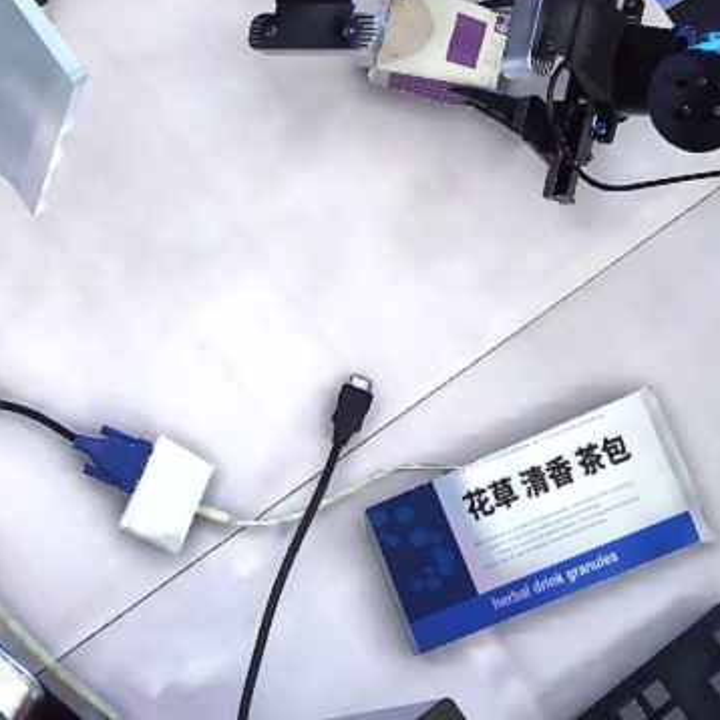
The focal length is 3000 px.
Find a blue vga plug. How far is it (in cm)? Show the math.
Pixel: (117, 463)
Edge pixels: (76, 438), (142, 471)
Span in pixels = √((142 - 76)² + (471 - 438)²) = 74 px
True span ≈ 4.3 cm
Distance from the camera = focal length × true span / span in pixels = 3000 × 4.3 / 74 = 174.3 cm
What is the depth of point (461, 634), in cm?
176.2
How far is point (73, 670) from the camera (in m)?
1.743
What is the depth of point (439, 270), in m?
1.826
